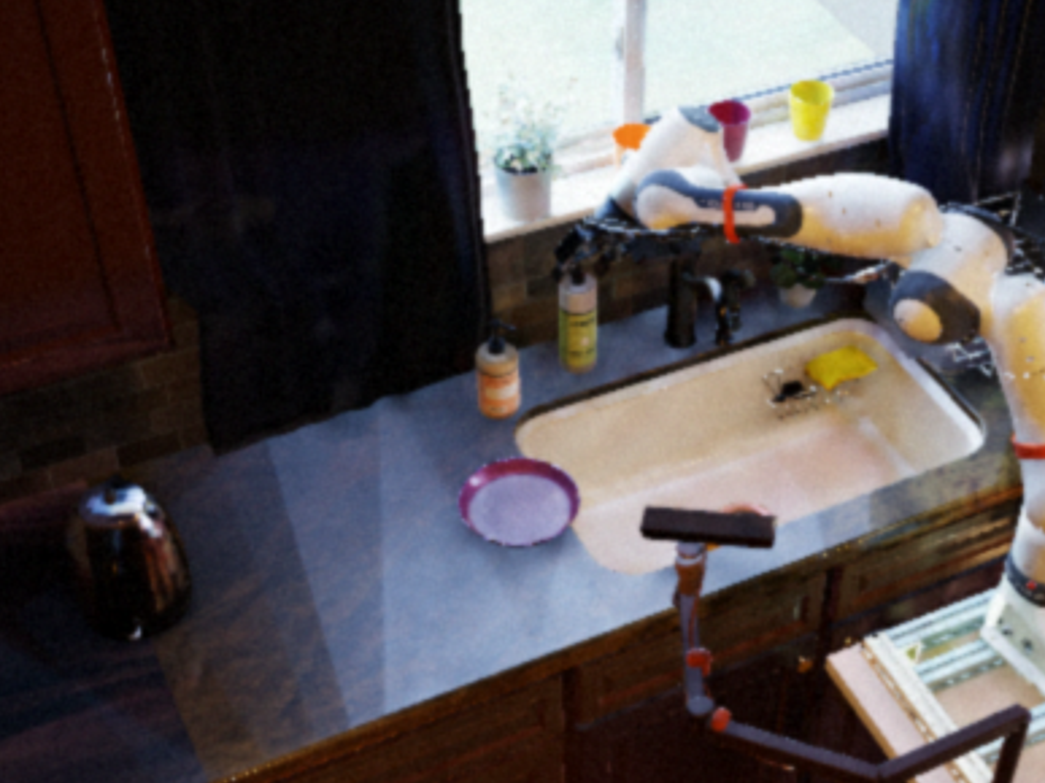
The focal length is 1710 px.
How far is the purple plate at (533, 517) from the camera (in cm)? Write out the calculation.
Real size ≈ 18.6 cm
Opposite edges: (459, 503), (580, 503)
Size in the image = 580 − 459 = 121 px
Depth = focal length × real size ÷ size in the image = 1710 × 18.6 ÷ 121 = 262.9 cm
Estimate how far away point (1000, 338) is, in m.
2.229
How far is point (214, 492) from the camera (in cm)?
262.0
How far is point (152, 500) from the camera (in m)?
2.340
